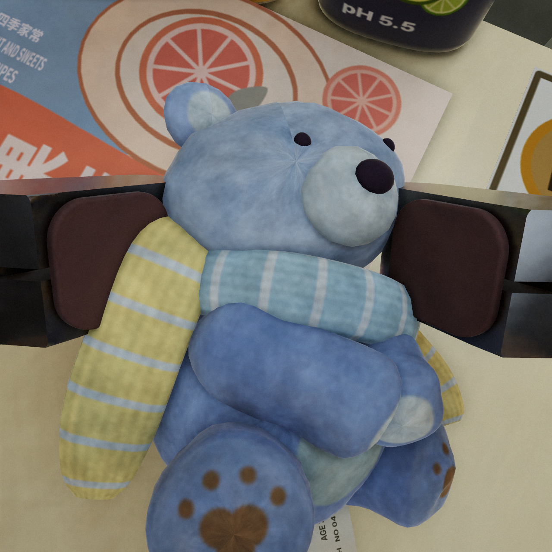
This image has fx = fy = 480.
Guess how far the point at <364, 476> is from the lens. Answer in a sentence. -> The range from the camera to the point at <364, 476> is 0.125 metres.
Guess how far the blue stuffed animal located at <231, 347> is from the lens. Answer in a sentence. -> The range from the camera to the blue stuffed animal located at <231, 347> is 0.104 metres.
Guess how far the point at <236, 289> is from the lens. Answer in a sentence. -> The range from the camera to the point at <236, 289> is 0.109 metres.
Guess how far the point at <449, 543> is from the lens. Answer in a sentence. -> The range from the camera to the point at <449, 543> is 0.192 metres.
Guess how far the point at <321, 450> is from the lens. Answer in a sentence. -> The range from the camera to the point at <321, 450> is 0.113 metres.
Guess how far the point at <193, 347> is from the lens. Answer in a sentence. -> The range from the camera to the point at <193, 347> is 0.111 metres.
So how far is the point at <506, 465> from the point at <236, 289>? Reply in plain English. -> Straight-line distance, the point at <506, 465> to the point at <236, 289>: 0.156 metres.
